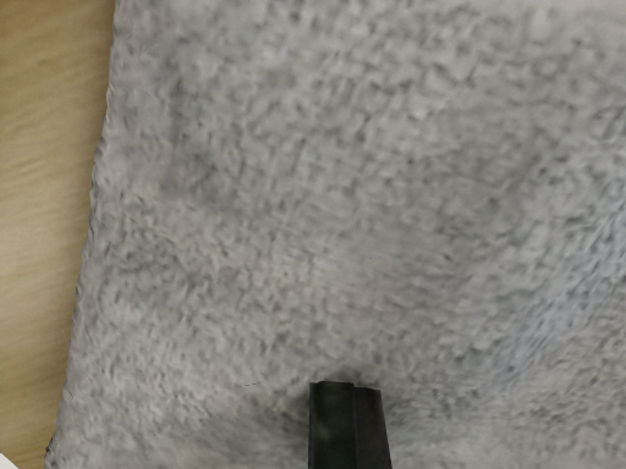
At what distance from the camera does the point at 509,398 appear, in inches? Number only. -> 3.6
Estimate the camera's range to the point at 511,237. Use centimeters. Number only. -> 6.9
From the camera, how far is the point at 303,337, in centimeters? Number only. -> 8.2
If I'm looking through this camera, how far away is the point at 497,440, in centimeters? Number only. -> 10.0
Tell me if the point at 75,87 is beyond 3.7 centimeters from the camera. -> Yes.
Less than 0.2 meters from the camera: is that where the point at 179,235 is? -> Yes.
